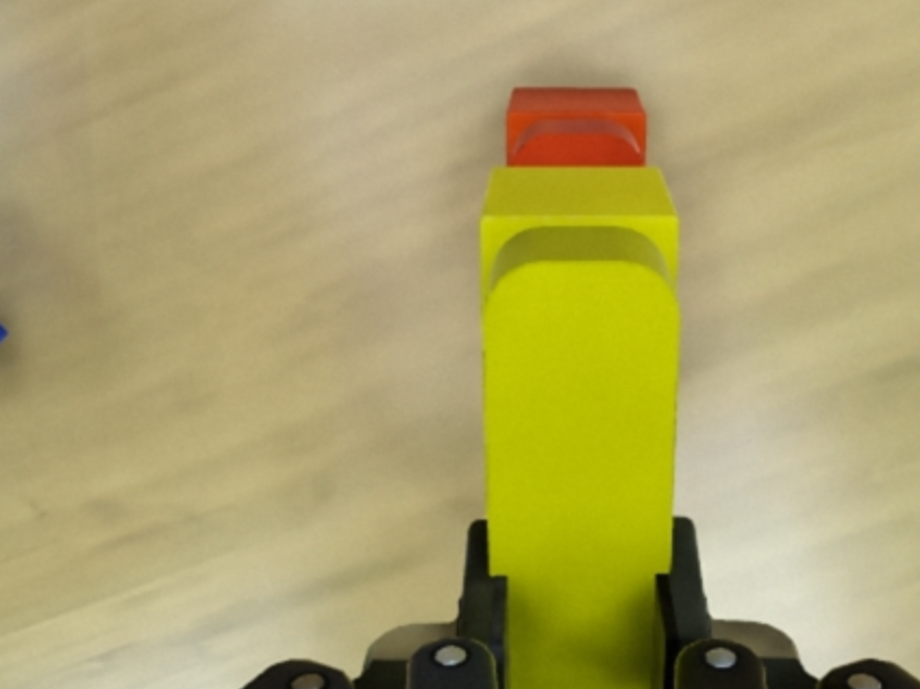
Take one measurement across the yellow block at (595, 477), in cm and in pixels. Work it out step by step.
Real span ≈ 2.8 cm
Endpoints: (485, 480), (674, 476)
Apparent span = √((674 - 485)² + (480 - 476)²) = 189 px
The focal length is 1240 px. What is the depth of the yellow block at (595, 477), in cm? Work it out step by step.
Distance from the camera = focal length · real span / apparent span = 1240 · 2.8 / 189 = 18.4 cm
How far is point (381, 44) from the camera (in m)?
0.305
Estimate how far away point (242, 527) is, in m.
0.353
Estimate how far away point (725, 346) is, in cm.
33.3
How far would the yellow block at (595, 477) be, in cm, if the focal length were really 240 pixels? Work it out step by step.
Distance from the camera = focal length · real span / apparent span = 240 · 2.8 / 189 = 3.6 cm
